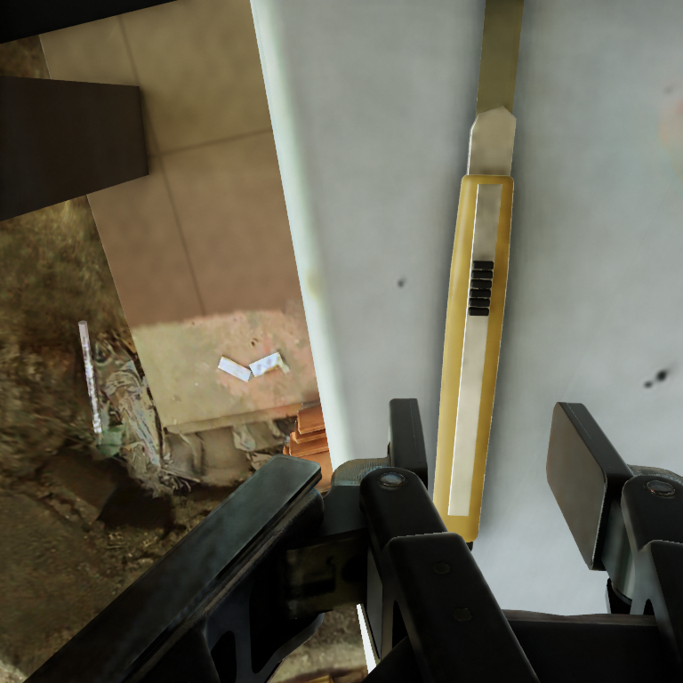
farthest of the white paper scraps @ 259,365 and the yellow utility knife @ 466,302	The white paper scraps.
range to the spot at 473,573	9.1 cm.
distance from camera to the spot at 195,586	8.9 cm.
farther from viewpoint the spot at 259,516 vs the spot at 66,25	The spot at 66,25.
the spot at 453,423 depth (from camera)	19.5 cm.
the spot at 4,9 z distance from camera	82.3 cm.
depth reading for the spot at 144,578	9.1 cm.
